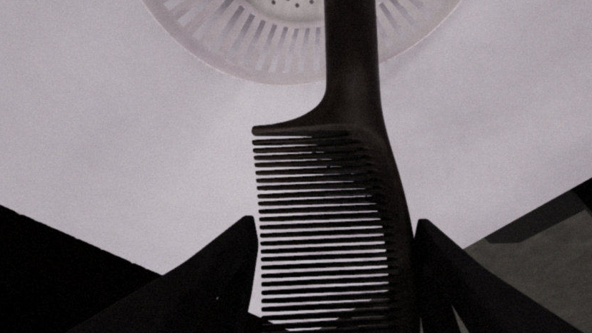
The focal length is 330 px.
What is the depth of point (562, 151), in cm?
29.3
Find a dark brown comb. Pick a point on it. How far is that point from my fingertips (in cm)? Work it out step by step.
Where the fingertips would meet: pixel (335, 231), depth ≈ 11.3 cm
Dark brown comb: pixel (352, 124), depth ≈ 11.0 cm
Ahead = object depth - fingertip depth = 11.0 - 11.3 = -0.3 cm
Right of the fingertips ≈ 0.5 cm
Down from the fingertips ≈ -3.6 cm
Straight-line distance = √(ahead² + right² + down²) = √((-0.3)² + 0.5² + (-3.6)²) = 3.6 cm
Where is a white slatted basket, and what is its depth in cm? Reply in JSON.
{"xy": [293, 18], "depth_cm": 21.5}
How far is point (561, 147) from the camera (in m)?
0.29
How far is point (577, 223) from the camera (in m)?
1.29
